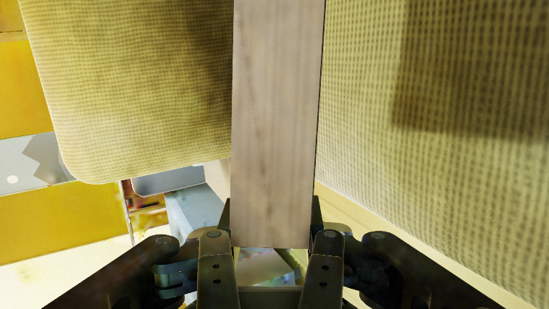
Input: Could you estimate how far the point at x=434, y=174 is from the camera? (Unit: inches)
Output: About 11.6 in.
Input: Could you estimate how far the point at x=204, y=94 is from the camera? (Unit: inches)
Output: About 27.0 in.
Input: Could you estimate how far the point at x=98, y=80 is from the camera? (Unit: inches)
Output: About 24.5 in.
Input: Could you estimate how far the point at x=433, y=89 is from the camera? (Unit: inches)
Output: About 11.4 in.
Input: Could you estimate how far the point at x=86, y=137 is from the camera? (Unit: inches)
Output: About 24.9 in.
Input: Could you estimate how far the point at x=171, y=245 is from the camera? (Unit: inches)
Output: About 5.9 in.
